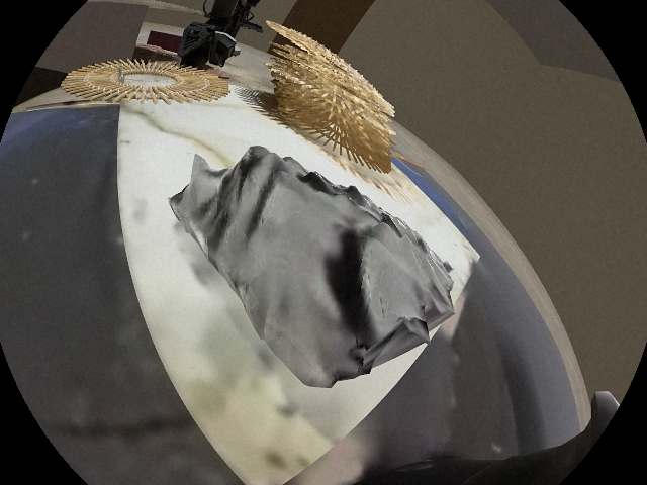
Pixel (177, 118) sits 223 mm from the camera.
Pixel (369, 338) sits 81 mm from the camera.
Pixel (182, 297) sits 109 mm from the camera.
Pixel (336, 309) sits 85 mm from the camera.
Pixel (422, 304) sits 88 mm from the camera.
